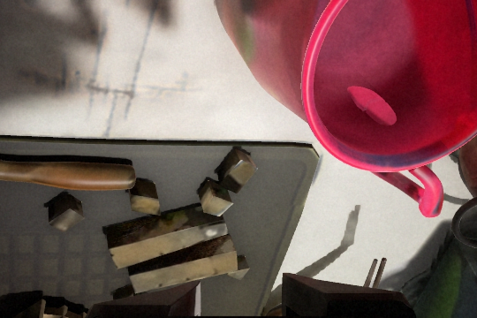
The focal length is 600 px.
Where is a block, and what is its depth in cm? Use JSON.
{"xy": [246, 168], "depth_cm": 34.2}
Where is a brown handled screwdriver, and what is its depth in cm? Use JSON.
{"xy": [109, 179], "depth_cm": 32.2}
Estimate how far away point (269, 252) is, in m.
0.402
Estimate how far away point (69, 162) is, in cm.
32.0
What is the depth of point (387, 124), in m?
0.270
